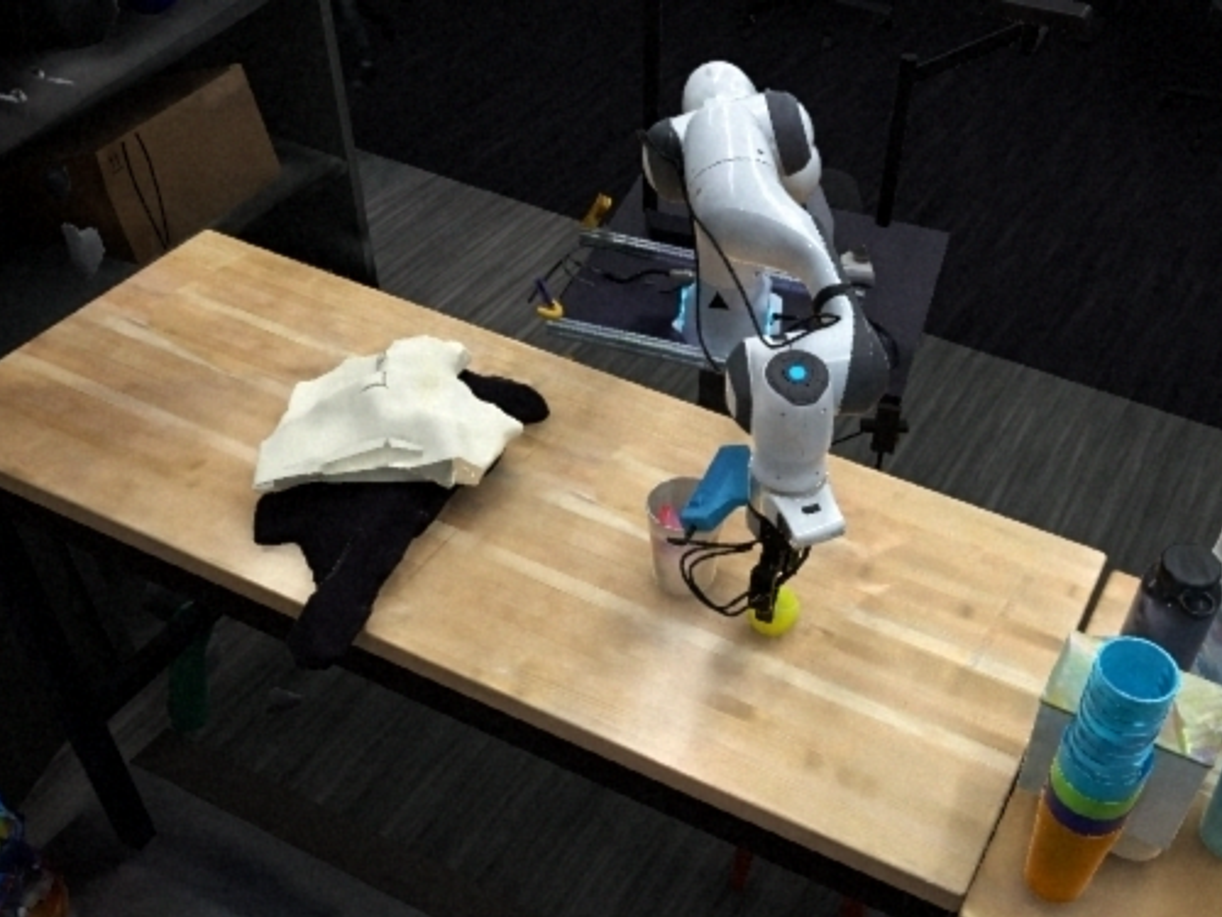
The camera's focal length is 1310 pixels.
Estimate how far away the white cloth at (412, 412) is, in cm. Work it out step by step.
Physical span ≈ 30.4 cm
Opposite edges: (281, 416), (500, 410)
Apparent span = sqrt((500 - 281)^2 + (416 - 410)^2) = 219 px
Distance = focal length * physical span / apparent span = 1310 * 30.4 / 219 = 181.8 cm
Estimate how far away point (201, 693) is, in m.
2.697
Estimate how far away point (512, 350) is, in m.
2.001
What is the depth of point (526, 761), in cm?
271.7
